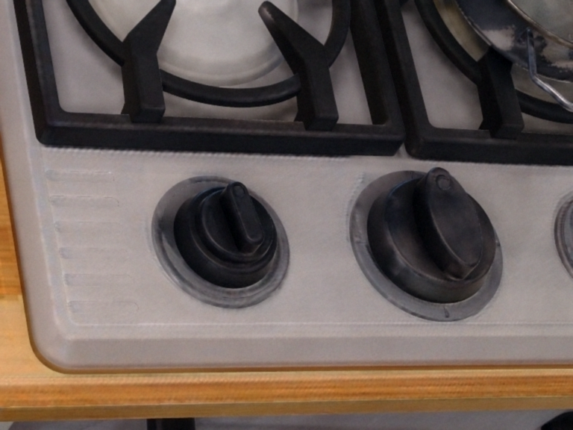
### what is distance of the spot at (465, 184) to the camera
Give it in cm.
Roughly 79.4 centimetres.

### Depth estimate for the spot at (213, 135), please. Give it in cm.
Close to 74.7 centimetres.

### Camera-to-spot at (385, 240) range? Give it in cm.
It's 75.4 centimetres away.

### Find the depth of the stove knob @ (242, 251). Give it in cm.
It's roughly 72.0 centimetres from the lens.

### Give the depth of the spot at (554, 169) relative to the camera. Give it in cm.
It's 81.5 centimetres away.

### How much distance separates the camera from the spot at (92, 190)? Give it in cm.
Maybe 72.7 centimetres.

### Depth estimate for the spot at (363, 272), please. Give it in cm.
That's 75.5 centimetres.

